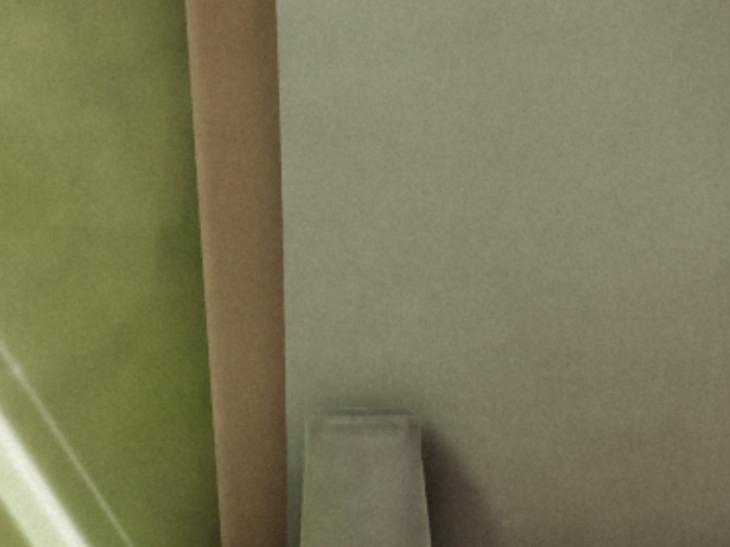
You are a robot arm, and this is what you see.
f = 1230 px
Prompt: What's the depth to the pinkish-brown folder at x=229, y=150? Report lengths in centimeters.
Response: 8.5

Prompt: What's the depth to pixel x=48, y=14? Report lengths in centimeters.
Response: 8.5

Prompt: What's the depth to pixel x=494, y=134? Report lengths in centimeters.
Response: 8.4

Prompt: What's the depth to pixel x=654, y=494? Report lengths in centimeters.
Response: 9.2

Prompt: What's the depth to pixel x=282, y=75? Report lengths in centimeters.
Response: 8.3

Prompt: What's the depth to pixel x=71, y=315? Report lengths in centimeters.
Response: 9.0

